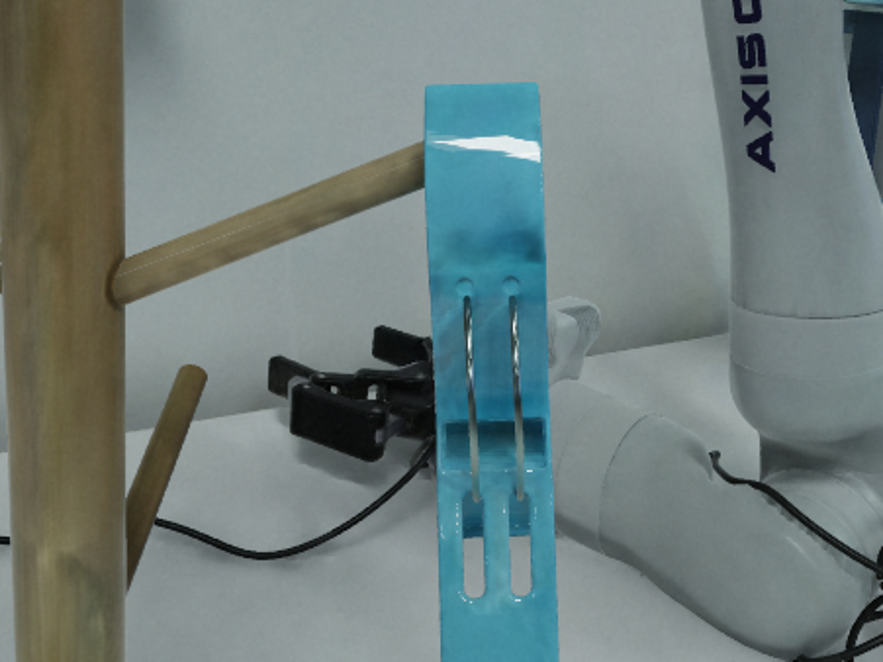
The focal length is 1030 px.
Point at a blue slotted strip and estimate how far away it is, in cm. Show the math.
Location: (513, 471)
Endpoints: (434, 375), (547, 371)
Span in pixels = sqrt((547 - 434)^2 + (375 - 371)^2) = 113 px
Real span: about 2.2 cm
Depth = focal length * real span / span in pixels = 1030 * 2.2 / 113 = 20.1 cm
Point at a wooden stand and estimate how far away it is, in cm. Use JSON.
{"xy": [73, 367], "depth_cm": 20.2}
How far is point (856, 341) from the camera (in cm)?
43.7
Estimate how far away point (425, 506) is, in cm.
56.0
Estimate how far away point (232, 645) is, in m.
0.434
